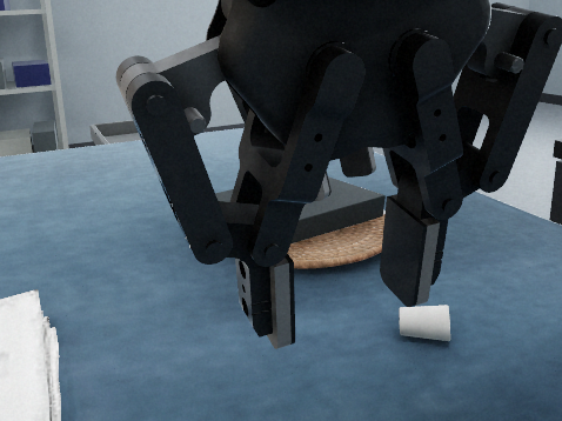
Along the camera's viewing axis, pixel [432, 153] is 0.174 metres out.
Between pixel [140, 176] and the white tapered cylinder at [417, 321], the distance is 0.416 metres.
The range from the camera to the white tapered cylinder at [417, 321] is 0.335 metres.
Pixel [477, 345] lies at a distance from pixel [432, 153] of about 0.199 metres.
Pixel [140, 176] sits 0.657 metres from the camera.
